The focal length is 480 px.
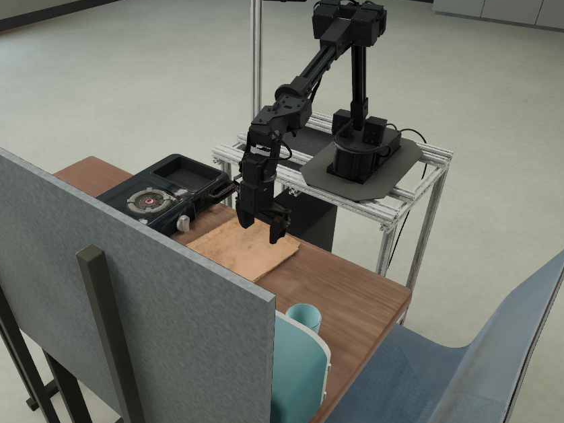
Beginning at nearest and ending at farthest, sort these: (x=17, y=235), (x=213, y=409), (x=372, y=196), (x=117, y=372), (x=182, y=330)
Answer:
1. (x=182, y=330)
2. (x=213, y=409)
3. (x=117, y=372)
4. (x=17, y=235)
5. (x=372, y=196)

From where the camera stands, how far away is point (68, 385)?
103.7cm

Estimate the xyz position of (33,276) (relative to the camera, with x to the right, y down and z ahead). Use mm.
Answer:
(-359, 94, 663)

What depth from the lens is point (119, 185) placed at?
98.5cm

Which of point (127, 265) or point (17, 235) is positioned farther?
point (17, 235)

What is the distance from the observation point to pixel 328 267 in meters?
0.870

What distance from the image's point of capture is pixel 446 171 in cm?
122.5

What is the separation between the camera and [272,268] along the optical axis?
854 mm

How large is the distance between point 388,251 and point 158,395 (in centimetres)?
62.1

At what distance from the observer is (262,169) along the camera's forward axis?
2.201 feet

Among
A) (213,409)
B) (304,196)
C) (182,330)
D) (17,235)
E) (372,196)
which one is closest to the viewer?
(182,330)

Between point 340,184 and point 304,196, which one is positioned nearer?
point 340,184

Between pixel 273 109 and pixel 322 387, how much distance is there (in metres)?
0.369

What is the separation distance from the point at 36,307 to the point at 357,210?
63.5 centimetres

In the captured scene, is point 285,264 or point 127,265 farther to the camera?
point 285,264

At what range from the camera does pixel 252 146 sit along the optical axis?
682 mm

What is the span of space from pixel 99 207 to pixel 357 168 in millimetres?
684

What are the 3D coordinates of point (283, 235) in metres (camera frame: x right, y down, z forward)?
(0.002, 0.038, 0.764)

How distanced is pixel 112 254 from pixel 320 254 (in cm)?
48.7

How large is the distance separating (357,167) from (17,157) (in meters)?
0.691

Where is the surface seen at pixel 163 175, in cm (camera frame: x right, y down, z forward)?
(-26.4, -8.2, 106.3)

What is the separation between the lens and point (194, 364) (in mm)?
486

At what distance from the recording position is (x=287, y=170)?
1.122 metres
